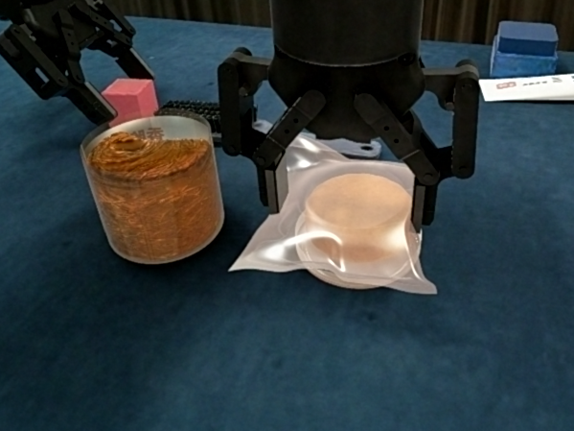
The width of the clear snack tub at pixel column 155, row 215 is 3.0 inches.
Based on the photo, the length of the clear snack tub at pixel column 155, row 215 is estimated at 4.2 inches.
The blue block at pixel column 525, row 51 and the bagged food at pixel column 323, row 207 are 13.8 inches apart.
